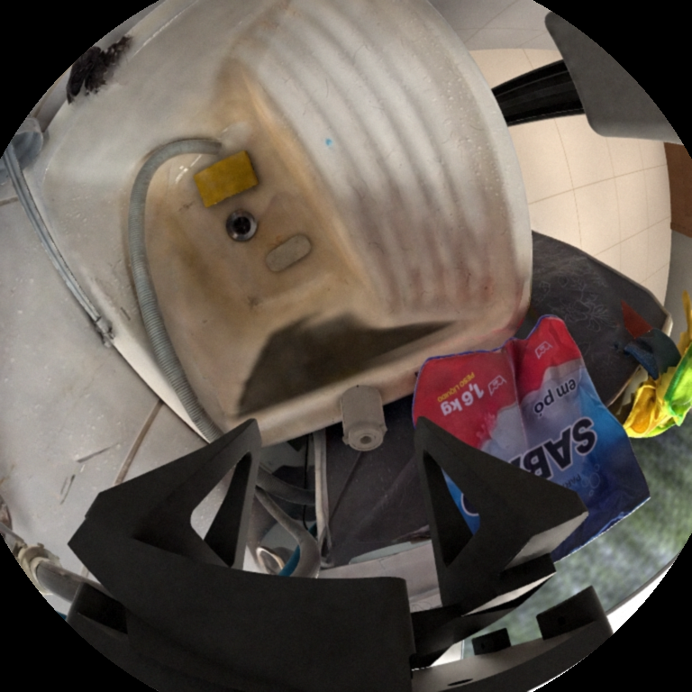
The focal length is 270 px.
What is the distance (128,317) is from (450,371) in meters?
0.373

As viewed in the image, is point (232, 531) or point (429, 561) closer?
point (232, 531)

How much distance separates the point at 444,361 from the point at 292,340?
0.265 metres

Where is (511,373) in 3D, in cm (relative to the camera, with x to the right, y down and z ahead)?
(14.8, 2.5, 21.0)

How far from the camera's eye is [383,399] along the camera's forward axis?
0.315m

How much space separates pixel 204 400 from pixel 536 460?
0.391m

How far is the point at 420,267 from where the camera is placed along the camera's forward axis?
306 millimetres

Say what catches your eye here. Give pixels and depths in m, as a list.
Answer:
- grey ribbed drain hose [175, 377]: 0.280 m
- dark blue cloth [644, 351]: 0.180 m
- long grey rod [82, 295]: 0.195 m
- plastic cylindrical fitting [368, 436]: 0.270 m

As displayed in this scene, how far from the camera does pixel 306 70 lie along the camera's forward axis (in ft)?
0.576

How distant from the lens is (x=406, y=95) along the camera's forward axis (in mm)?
176

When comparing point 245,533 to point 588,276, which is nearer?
point 245,533

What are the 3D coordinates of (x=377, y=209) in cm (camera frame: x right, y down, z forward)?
(3.5, -15.2, 27.4)

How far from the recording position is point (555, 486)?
0.145 ft

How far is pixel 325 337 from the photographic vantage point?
407 millimetres

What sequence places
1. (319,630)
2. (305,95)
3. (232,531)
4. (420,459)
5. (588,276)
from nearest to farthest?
(319,630) → (232,531) → (420,459) → (305,95) → (588,276)

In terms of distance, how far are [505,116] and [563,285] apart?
0.395 metres

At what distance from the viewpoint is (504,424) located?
7.52 inches

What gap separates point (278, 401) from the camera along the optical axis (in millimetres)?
340
